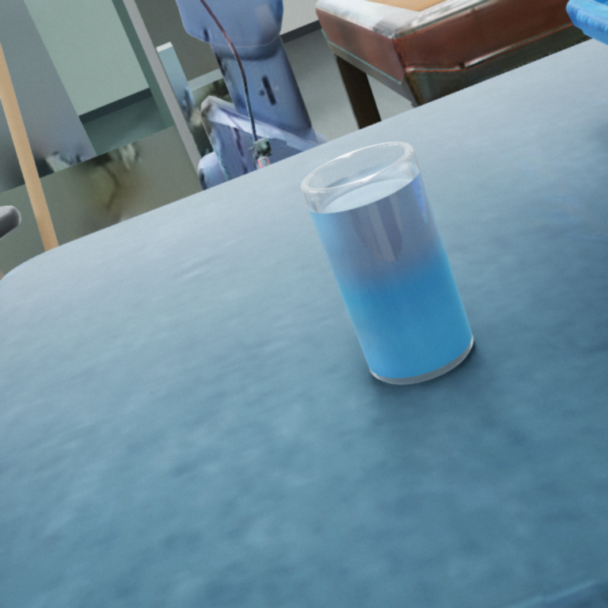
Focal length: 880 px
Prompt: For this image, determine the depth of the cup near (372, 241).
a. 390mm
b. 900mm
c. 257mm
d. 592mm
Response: a

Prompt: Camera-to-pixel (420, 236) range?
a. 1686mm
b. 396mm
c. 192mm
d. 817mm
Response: b

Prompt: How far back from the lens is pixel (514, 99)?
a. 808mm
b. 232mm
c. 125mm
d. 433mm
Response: a

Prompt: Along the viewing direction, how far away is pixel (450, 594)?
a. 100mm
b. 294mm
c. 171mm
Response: b

